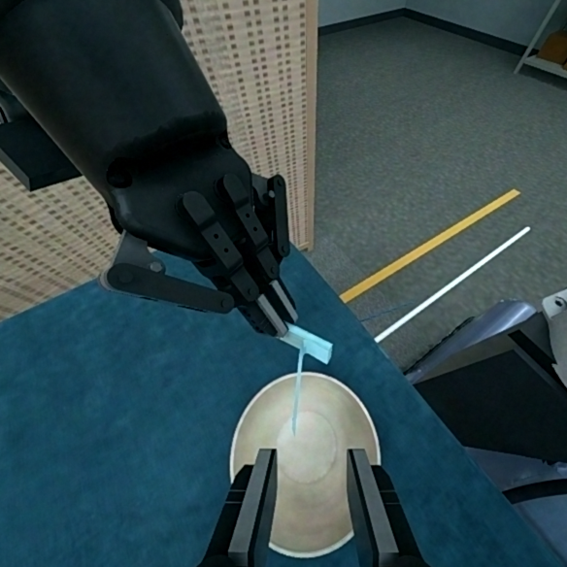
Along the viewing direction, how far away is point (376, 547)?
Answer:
Around 0.059 m.
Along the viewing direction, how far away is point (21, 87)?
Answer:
Around 0.099 m.
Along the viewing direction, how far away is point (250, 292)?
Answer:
Around 0.150 m.
